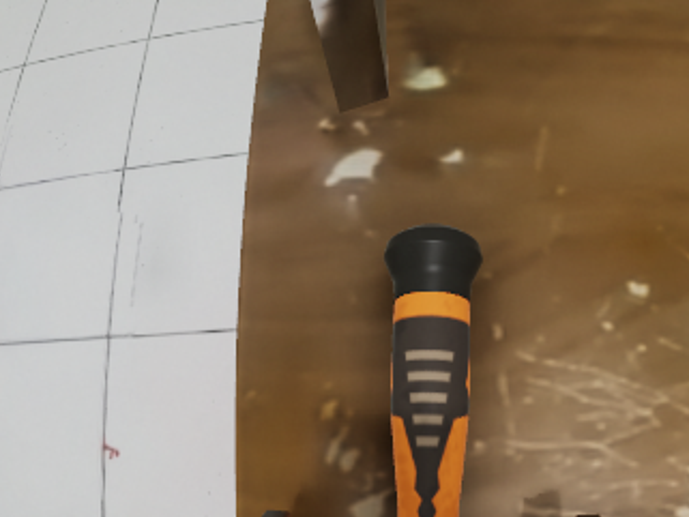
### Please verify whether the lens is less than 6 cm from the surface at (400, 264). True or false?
false

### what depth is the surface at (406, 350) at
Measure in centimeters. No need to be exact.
The depth of the surface at (406, 350) is 12 cm.

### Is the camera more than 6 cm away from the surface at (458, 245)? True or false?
true

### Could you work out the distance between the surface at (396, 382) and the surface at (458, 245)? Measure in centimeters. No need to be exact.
As the crow flies, the surface at (396, 382) to the surface at (458, 245) is 3 cm.

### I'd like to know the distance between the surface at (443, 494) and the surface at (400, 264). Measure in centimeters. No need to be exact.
The surface at (400, 264) lies at a distance from the surface at (443, 494) of about 4 cm.

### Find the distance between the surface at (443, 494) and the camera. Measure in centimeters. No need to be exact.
Measured from the camera, the surface at (443, 494) is 11 cm away.

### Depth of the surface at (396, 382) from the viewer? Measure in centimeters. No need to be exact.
The estimated depth of the surface at (396, 382) from the camera is 12 cm.

